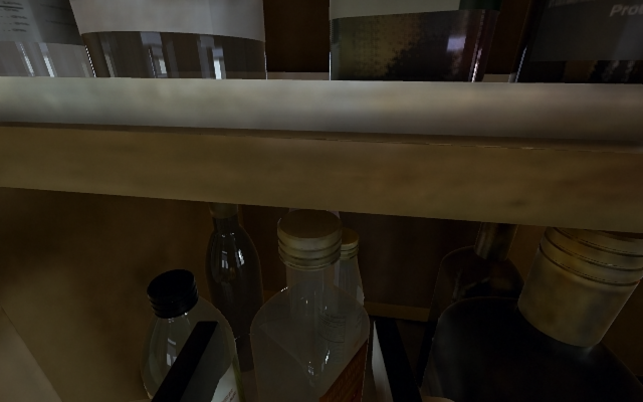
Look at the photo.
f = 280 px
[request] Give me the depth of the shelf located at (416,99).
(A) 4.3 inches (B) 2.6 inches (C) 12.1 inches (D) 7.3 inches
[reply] B
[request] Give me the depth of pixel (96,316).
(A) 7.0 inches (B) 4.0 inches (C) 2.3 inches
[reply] A
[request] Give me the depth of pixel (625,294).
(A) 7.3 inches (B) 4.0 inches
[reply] B
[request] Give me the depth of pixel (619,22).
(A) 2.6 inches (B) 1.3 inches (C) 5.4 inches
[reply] A
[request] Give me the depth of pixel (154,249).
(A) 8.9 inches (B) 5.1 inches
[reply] A
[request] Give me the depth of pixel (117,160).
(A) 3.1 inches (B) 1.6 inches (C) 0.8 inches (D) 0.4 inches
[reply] A
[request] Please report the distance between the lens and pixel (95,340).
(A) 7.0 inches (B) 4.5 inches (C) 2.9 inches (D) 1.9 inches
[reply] A
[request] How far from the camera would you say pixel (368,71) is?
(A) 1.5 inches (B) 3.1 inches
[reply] B
